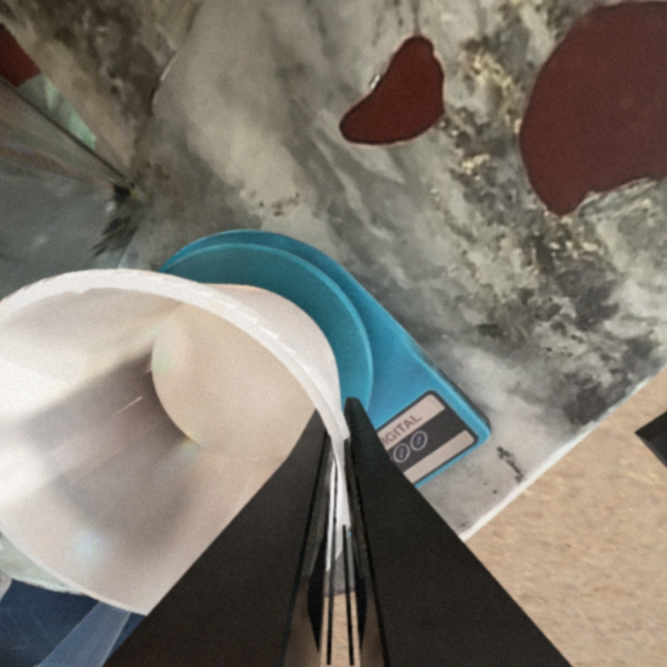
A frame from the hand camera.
Verify: the spot at pixel x=85, y=492 has smaller depth from the camera than the spot at pixel x=106, y=181. Yes.
The spot at pixel x=204, y=592 — depth? (Unit: inches) Leave out the unit. 1.4
What's the distance from my viewpoint to the spot at pixel x=92, y=571? (Unit: inches) Leave out the unit. 3.7
How far is the spot at pixel x=220, y=398 from the spot at pixel x=111, y=310? (Unit: inches) Leave out the unit. 2.6
Is the spot at pixel x=456, y=398 out past 2.8 inches from the camera? Yes.
